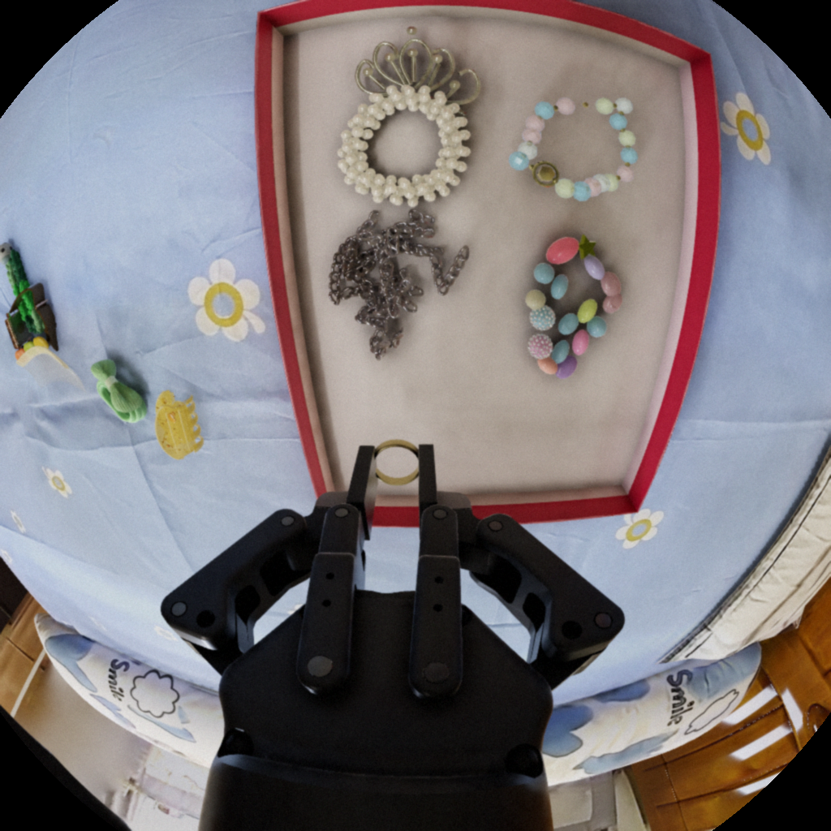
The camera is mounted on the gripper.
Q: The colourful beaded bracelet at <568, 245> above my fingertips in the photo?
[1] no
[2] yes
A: 2
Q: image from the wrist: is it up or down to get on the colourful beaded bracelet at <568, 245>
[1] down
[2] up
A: 2
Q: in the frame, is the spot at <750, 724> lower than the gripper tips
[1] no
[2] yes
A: 2
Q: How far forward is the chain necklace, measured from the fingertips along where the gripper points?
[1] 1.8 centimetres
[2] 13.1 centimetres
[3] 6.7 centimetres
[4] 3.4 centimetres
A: 4
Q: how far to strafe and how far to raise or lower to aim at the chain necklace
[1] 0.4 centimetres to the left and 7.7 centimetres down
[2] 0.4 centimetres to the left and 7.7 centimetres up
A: 2
